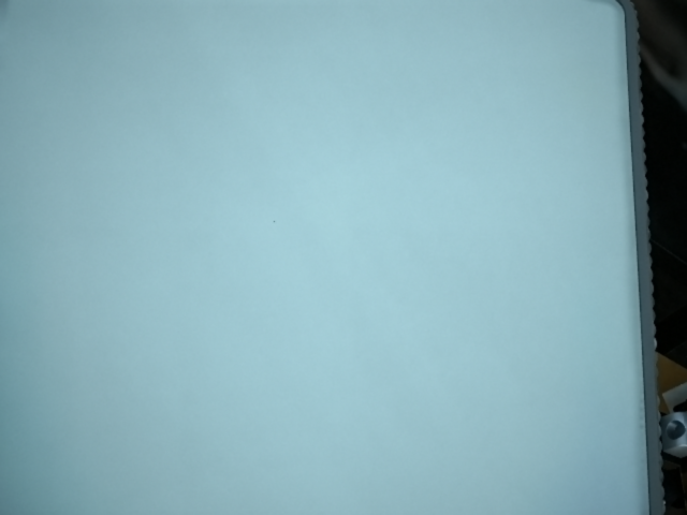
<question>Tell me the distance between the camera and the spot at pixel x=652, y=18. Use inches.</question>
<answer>45 in</answer>
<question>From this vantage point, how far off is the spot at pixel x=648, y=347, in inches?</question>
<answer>27 in</answer>
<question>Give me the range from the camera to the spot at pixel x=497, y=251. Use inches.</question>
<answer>27 in</answer>
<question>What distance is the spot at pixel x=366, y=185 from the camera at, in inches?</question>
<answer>27 in</answer>
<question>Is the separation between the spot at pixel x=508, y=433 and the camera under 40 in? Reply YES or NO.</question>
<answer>YES</answer>
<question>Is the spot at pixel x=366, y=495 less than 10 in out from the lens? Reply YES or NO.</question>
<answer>NO</answer>
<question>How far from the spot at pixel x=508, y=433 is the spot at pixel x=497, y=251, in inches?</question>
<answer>3 in</answer>
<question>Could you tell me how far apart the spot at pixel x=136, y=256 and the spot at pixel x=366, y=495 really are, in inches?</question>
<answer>5 in</answer>
